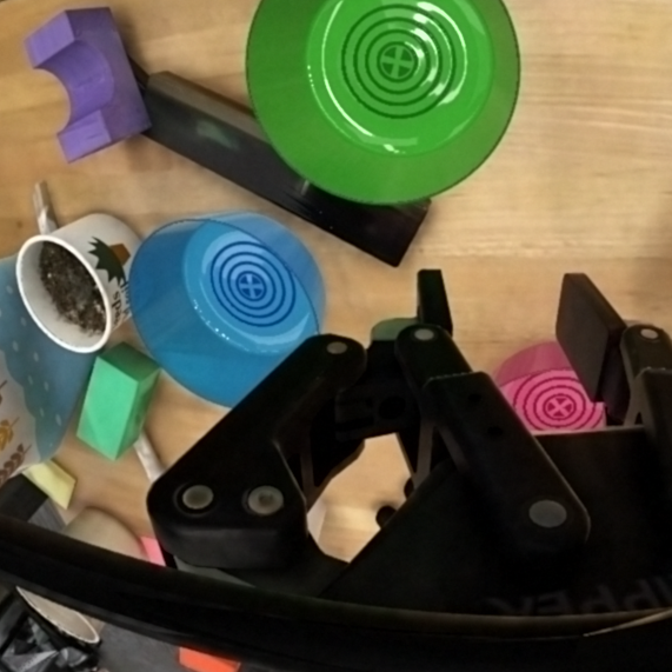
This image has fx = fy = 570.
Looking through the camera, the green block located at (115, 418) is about 38.9 cm away.
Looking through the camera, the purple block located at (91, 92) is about 27.4 cm away.
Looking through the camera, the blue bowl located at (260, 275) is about 33.9 cm away.
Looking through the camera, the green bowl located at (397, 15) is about 24.0 cm away.
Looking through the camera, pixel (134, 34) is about 28.5 cm away.
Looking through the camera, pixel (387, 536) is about 7.6 cm away.
